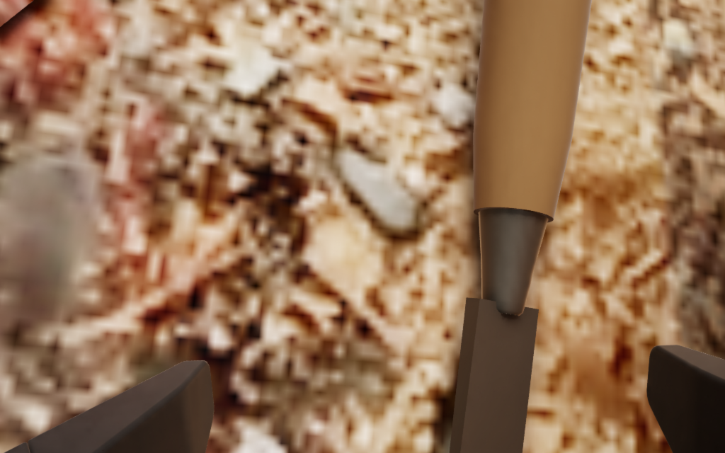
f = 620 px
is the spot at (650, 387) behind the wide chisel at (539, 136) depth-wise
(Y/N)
N
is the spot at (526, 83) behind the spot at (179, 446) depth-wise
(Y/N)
Y
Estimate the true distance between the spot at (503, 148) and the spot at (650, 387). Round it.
4 in
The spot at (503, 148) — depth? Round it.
7 in
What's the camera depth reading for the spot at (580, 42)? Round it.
7 in
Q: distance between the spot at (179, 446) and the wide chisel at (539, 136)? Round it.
5 in
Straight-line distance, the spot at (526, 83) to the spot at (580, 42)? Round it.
1 in
